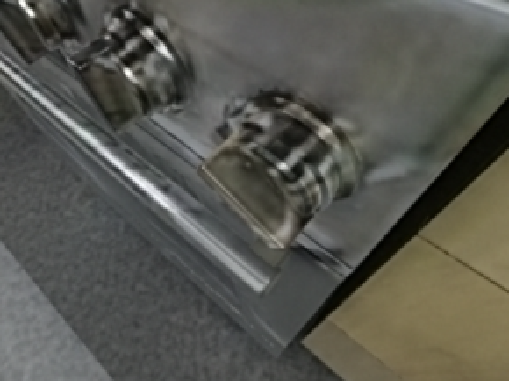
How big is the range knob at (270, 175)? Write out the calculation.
Actual span ≈ 4.2 cm
Edge pixels: (235, 210), (330, 117)
Apparent span = √((330 - 235)² + (210 - 117)²) = 133 px
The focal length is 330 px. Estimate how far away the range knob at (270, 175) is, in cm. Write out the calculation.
Depth = focal length · actual span / apparent span = 330 · 4.2 / 133 = 10.4 cm
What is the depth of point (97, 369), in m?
0.816
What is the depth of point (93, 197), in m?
1.069
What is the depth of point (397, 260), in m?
0.260
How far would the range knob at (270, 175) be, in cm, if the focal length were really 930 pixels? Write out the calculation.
Depth = focal length · actual span / apparent span = 930 · 4.2 / 133 = 29.4 cm
